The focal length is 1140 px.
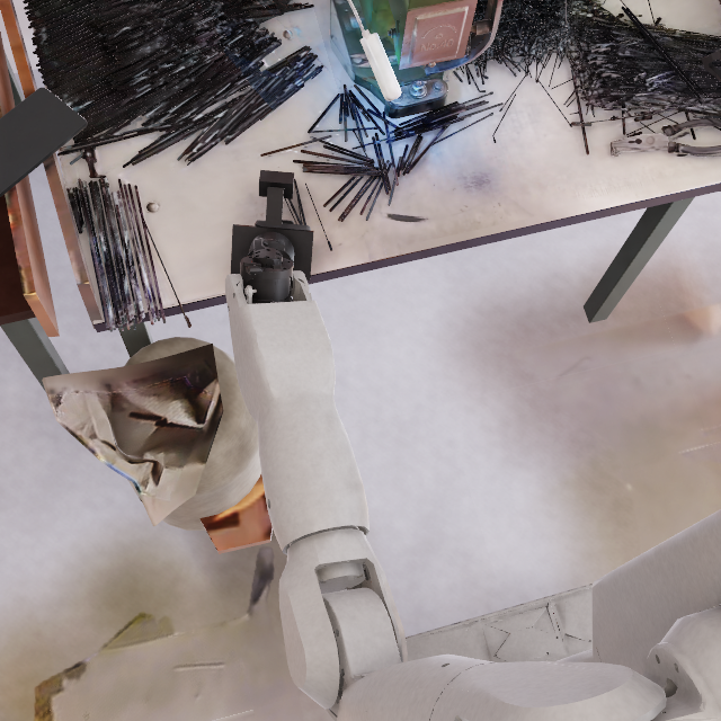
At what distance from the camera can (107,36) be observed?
5.294 ft

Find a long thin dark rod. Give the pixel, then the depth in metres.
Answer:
[133,267], 1.517 metres

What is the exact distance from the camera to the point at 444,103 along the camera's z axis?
1.62 meters

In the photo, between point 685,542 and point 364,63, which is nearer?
point 685,542

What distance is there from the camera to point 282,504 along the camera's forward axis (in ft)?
3.92

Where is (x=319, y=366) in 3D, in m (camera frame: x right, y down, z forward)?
(-0.045, 0.007, 1.261)

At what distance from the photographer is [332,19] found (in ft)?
5.38

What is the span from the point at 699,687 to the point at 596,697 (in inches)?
2.71

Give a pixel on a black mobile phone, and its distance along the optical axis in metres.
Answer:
(38, 125), 1.438 metres

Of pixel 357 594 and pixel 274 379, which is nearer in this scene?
pixel 357 594

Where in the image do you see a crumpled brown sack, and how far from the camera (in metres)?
(148,420), 1.613 metres

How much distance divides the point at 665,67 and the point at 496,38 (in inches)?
9.68

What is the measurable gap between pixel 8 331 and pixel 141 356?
0.644 feet

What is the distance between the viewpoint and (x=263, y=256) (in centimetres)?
131.7

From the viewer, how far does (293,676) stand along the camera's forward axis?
45.52 inches

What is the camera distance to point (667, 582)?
2.977 feet

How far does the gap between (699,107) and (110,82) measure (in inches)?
32.84

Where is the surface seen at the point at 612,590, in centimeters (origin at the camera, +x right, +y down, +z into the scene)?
(23.1, 21.2, 105.2)

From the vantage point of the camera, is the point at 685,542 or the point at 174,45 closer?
the point at 685,542

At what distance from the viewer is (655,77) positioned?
5.388ft
